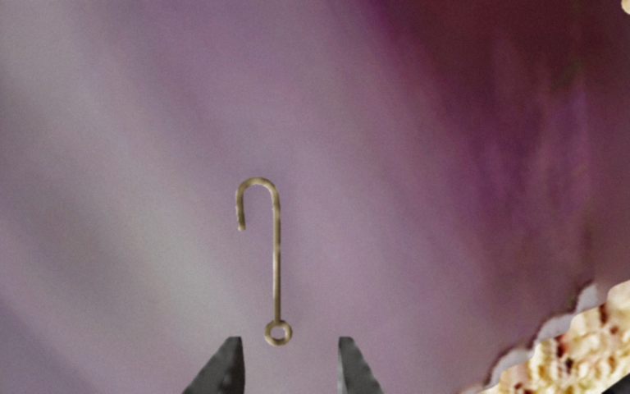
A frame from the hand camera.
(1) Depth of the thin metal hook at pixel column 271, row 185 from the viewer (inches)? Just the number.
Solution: 4.8
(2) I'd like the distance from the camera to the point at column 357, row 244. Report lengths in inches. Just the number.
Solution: 5.0
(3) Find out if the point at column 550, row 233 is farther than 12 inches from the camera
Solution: No.
